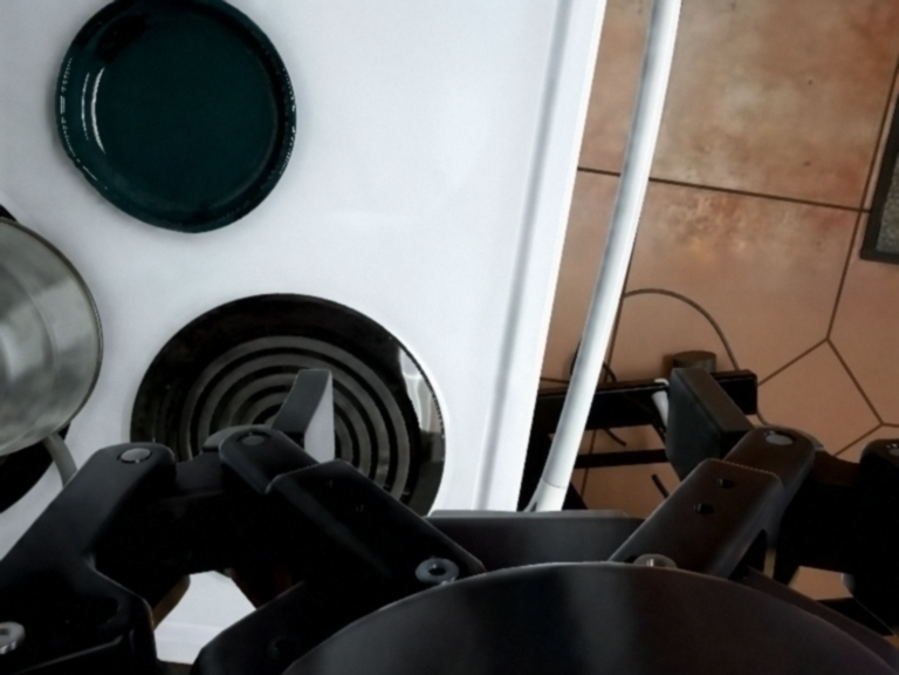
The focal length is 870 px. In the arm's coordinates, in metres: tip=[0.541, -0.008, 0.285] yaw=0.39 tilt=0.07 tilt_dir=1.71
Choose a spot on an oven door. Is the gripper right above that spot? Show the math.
Oven door: at (651, 109)
Going straight down, the gripper lands at: (460, 235)
Error right in the image ≈ 0.123 m
Error up in the image ≈ 0.072 m
Image right, in the arm's axes = (cos(yaw), sin(yaw)) = (cos(0.39), sin(0.39)) = (0.925, 0.380)
Image up, in the arm's axes = (-sin(yaw), cos(yaw)) = (-0.380, 0.925)
Move = error right * image right + error up * image up = 0.123 * (0.925, 0.380) + 0.072 * (-0.380, 0.925) = (0.086, 0.113) m
Target = tip + move = (0.541, -0.008) + (0.086, 0.113) = (0.627, 0.105) m
Distance to move = sqrt(0.086^2 + 0.113^2) = 0.142 m
Lined up (within 0.02 m)? 0.142 >= 0.02, so no
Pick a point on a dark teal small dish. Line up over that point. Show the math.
Dark teal small dish: at (179, 76)
Going straight down, the gripper lands at: (460, 235)
Error right in the image ≈ -0.155 m
Error up in the image ≈ 0.088 m
Image right, in the arm's axes = (cos(yaw), sin(yaw)) = (cos(0.39), sin(0.39)) = (0.925, 0.380)
Image up, in the arm's axes = (-sin(yaw), cos(yaw)) = (-0.380, 0.925)
Move = error right * image right + error up * image up = -0.155 * (0.925, 0.380) + 0.088 * (-0.380, 0.925) = (-0.177, 0.022) m
Target = tip + move = (0.541, -0.008) + (-0.177, 0.022) = (0.364, 0.014) m
Distance to move = sqrt((-0.177)^2 + 0.022^2) = 0.178 m
Already lined up (within 0.02 m)? 0.178 >= 0.02, so no
